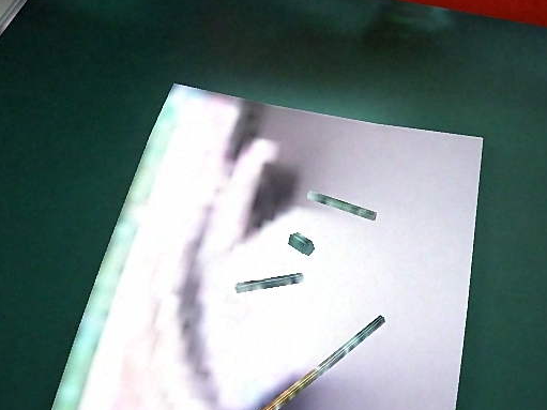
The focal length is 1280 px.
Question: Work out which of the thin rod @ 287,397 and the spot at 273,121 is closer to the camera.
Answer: the thin rod @ 287,397

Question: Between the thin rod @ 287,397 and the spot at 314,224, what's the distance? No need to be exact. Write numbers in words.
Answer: five centimetres

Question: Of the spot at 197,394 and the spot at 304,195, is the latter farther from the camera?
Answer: yes

